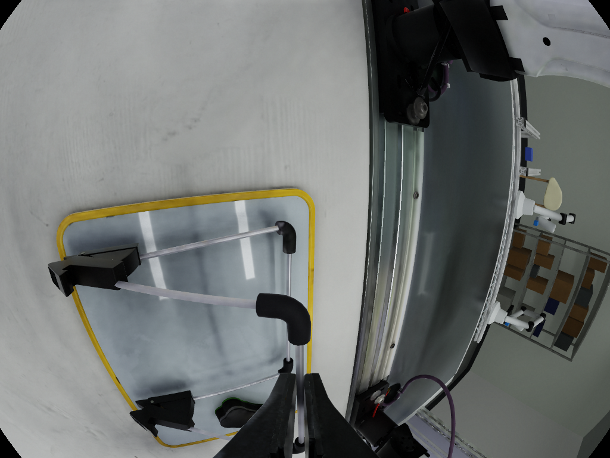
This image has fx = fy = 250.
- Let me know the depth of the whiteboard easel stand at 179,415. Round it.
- 15cm
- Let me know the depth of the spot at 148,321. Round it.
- 17cm
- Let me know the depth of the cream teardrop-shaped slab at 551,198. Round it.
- 110cm
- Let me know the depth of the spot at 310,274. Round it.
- 23cm
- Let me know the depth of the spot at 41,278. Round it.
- 11cm
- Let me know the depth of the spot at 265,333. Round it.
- 22cm
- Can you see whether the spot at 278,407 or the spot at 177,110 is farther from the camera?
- the spot at 177,110
